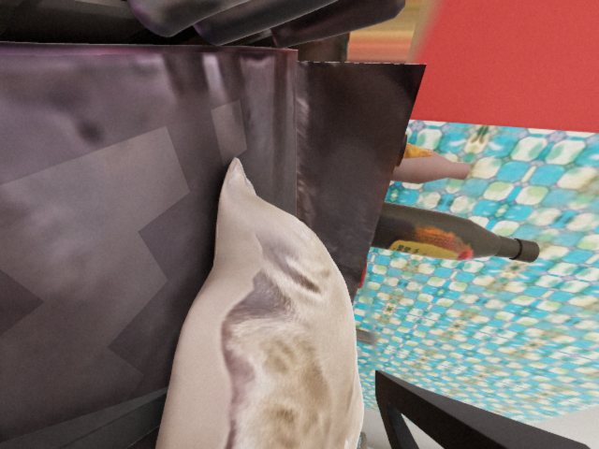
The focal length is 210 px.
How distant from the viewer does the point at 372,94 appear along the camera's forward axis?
0.738 ft

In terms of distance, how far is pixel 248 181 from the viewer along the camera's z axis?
166 mm

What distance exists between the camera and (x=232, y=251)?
110mm

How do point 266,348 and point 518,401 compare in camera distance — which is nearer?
point 266,348

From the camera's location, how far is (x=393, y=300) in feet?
2.213

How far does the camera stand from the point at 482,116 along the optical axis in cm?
34.1

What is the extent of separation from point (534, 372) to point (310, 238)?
1.065m

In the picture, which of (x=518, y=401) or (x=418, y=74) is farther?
(x=518, y=401)

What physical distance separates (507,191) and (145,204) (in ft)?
1.794

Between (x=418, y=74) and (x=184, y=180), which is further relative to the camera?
(x=418, y=74)

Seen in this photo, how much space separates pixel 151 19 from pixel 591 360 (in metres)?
1.110

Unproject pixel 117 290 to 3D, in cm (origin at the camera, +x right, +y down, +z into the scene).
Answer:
(-7.0, 2.5, 8.2)

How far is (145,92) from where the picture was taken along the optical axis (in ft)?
0.261

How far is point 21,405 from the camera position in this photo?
6.1cm

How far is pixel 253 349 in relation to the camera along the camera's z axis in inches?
3.64

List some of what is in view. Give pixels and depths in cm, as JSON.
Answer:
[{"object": "dark bottle", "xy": [408, 234], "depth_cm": 32.4}]

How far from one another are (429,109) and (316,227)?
0.269 m

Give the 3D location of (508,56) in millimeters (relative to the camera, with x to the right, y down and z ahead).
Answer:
(287, -231, 294)
